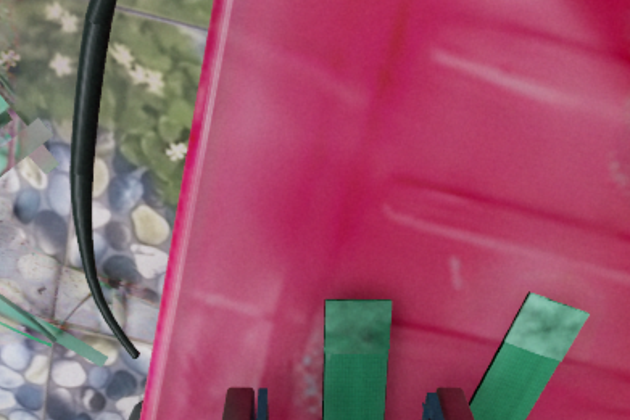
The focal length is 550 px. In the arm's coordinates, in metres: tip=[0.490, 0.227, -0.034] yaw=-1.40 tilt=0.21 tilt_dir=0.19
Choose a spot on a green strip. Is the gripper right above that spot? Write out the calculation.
Green strip: pixel (347, 330)
Spot straight below the gripper: (340, 392)
Error right in the picture ≈ 0.001 m
Error up in the picture ≈ 0.017 m
Picture right, in the arm's axes = (cos(yaw), sin(yaw)) = (cos(-1.40), sin(-1.40)) = (0.170, -0.985)
Picture up, in the arm's axes = (-sin(yaw), cos(yaw)) = (0.985, 0.170)
Move = error right * picture right + error up * picture up = 0.001 * (0.170, -0.985) + 0.017 * (0.985, 0.170) = (0.017, 0.002) m
New position = tip + move = (0.490, 0.227) + (0.017, 0.002) = (0.507, 0.229) m
Length of the move = sqrt(0.017^2 + 0.002^2) = 0.017 m
Lined up (within 0.02 m)? 0.017 < 0.02, so yes
